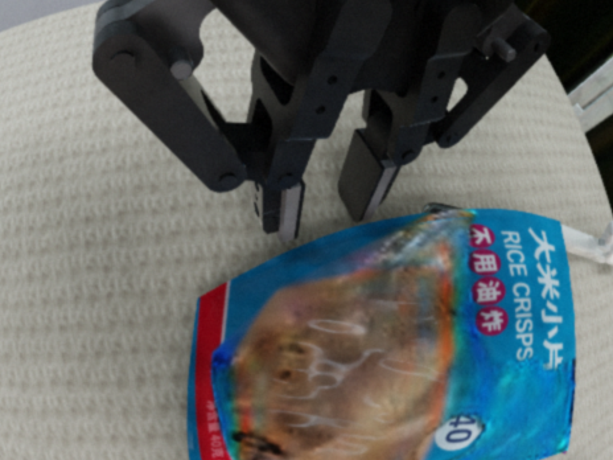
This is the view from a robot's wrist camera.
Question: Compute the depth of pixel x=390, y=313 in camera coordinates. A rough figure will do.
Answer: 13 cm

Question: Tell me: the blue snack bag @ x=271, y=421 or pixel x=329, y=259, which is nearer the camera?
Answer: the blue snack bag @ x=271, y=421

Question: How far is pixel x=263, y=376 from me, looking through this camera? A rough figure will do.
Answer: 12 cm

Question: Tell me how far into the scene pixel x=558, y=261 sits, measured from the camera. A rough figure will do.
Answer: 16 cm

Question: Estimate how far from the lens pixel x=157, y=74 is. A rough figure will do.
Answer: 7 cm

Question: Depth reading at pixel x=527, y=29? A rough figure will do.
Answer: 9 cm

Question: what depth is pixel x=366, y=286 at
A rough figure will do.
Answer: 13 cm

